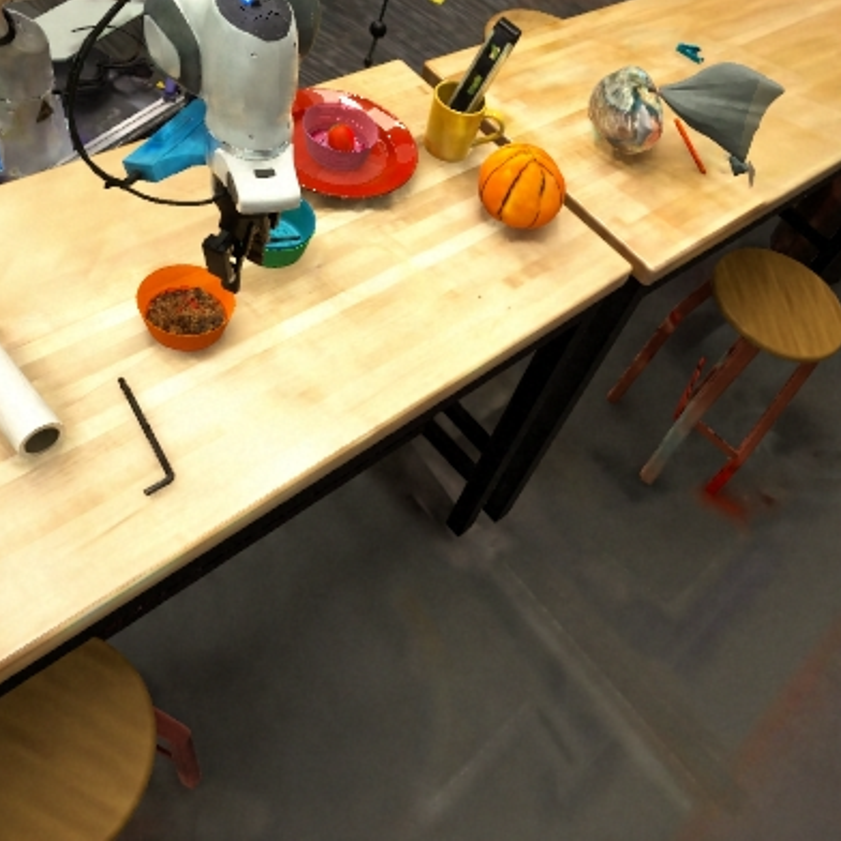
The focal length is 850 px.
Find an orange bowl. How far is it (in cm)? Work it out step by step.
Location: (183, 342)
Edges: (151, 272), (218, 339)
Apparent span = √((218 - 151)² + (339 - 272)²) = 95 px
Physical span ≈ 12.4 cm
Distance = focal length × physical span / apparent span = 850 × 12.4 / 95 = 110.9 cm
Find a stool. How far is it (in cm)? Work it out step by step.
Location: (805, 307)
Edges: (658, 445), (807, 268)
Apparent span = √((807 - 658)² + (445 - 268)²) = 231 px
Physical span ≈ 58.1 cm
Distance = focal length × physical span / apparent span = 850 × 58.1 / 231 = 213.8 cm
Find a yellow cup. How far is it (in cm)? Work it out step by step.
Location: (458, 127)
Edges: (429, 111), (491, 142)
Apparent span = √((491 - 429)² + (142 - 111)²) = 69 px
Physical span ≈ 11.4 cm
Distance = focal length × physical span / apparent span = 850 × 11.4 / 69 = 140.4 cm
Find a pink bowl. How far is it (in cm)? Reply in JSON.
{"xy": [359, 123], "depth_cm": 138.2}
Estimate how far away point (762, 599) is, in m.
2.267
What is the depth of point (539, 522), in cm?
222.1
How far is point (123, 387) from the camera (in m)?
1.026
